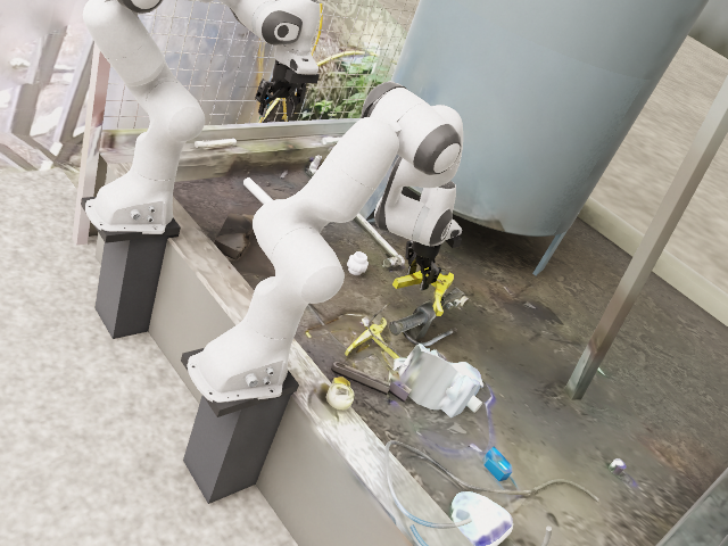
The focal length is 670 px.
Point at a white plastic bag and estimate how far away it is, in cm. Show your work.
Position in the image: (431, 369)
Edge pixels: (394, 362), (471, 395)
Size in the image = √((471 - 394)² + (395 - 362)²) = 84 px
Actual size ≈ 21.6 cm
Distance from the camera = focal length · actual size / size in the image = 670 · 21.6 / 84 = 172.3 cm
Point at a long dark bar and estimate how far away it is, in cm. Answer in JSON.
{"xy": [393, 379], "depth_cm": 173.4}
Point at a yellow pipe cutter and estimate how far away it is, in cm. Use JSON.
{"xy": [440, 288], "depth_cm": 188.0}
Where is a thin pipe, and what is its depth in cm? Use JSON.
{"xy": [388, 263], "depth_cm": 217.8}
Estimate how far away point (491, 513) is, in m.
1.477
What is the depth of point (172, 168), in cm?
171.4
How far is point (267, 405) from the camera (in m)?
1.508
